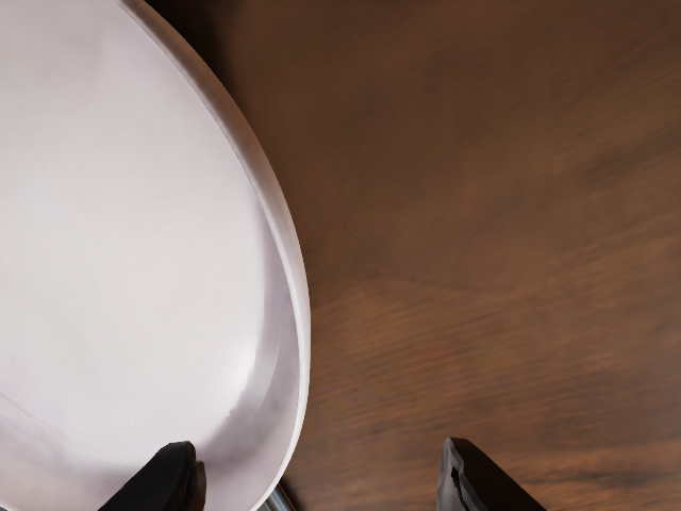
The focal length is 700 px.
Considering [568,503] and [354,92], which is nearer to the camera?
[354,92]

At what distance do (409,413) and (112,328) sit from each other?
9.0 cm

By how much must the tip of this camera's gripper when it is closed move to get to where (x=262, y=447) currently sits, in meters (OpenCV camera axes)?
(-0.019, 0.022, 0.097)

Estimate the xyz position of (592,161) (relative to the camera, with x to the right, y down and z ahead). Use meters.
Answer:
(0.061, -0.023, 0.170)

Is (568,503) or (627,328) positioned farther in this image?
(568,503)

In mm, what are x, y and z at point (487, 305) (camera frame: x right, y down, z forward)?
(40, 13, 191)

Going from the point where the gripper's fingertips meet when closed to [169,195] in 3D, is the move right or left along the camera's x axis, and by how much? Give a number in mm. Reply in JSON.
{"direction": "left", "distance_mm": 40}

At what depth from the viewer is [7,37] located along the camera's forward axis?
17.3 centimetres

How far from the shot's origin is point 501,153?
0.176 m

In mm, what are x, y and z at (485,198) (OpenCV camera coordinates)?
(37, -15, 181)

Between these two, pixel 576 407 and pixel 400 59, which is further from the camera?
pixel 576 407

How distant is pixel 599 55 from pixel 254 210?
8.7 cm

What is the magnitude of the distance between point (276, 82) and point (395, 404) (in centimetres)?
9.9

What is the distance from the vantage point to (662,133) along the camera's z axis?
0.539 feet

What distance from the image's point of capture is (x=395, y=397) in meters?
0.209

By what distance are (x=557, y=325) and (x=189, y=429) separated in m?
0.110

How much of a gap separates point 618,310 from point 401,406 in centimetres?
6.8

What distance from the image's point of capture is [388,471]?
8.63 inches

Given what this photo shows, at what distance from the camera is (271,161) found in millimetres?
192

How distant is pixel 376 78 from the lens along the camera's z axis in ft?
0.581

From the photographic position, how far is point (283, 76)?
18.3cm

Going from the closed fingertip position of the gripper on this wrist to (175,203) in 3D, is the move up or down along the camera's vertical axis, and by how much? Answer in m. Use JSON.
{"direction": "up", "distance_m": 0.044}

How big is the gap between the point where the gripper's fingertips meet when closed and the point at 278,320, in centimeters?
8.2

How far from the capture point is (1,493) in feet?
0.771

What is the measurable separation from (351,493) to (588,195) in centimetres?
12.0
